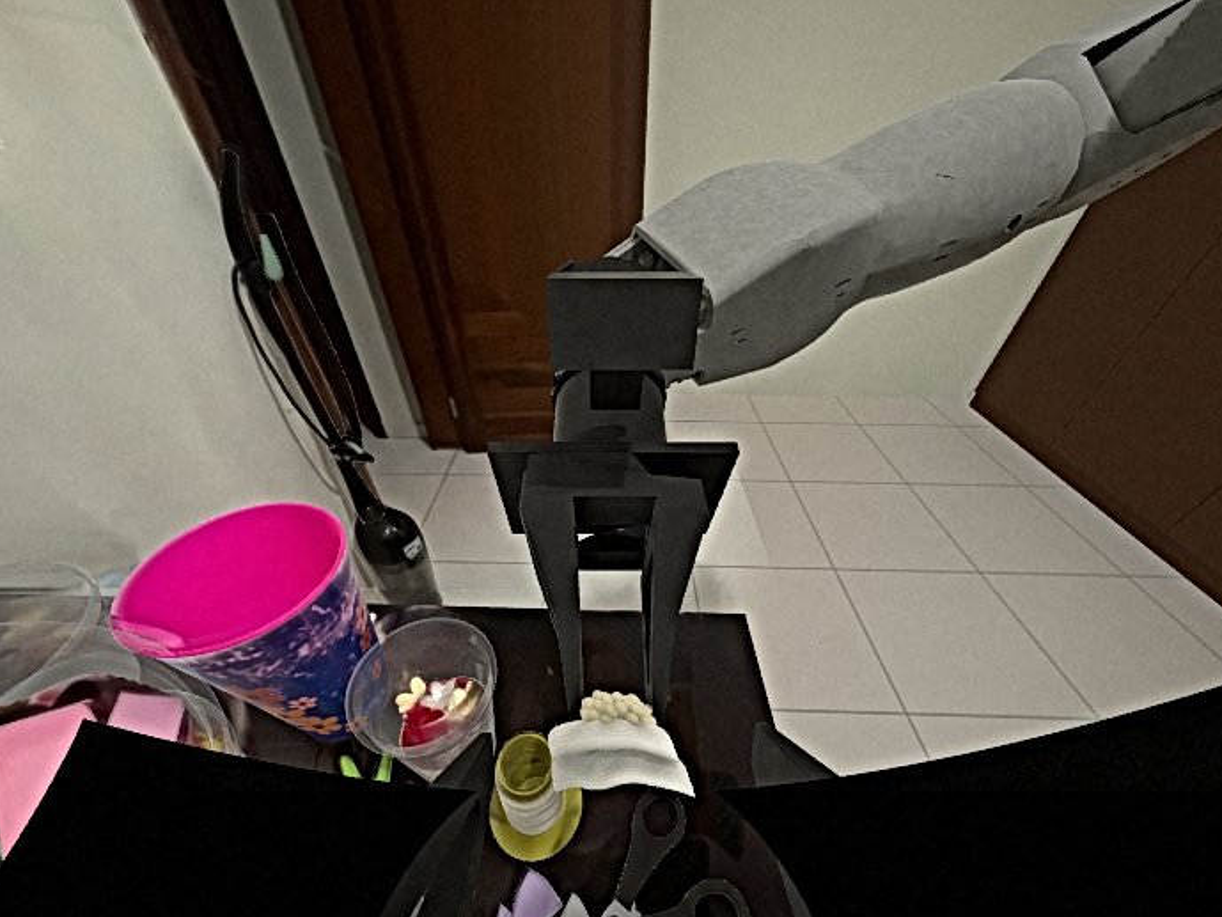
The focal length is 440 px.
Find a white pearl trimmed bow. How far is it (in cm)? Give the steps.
Location: (628, 726)
Edges: (548, 740), (672, 743)
Span in the image = √((672 - 548)² + (743 - 740)²) = 124 px
True span ≈ 3.4 cm
Depth = focal length × true span / span in the image = 440 × 3.4 / 124 = 12.1 cm
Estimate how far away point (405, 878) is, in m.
0.068
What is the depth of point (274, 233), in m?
0.756
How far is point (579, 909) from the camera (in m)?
0.233
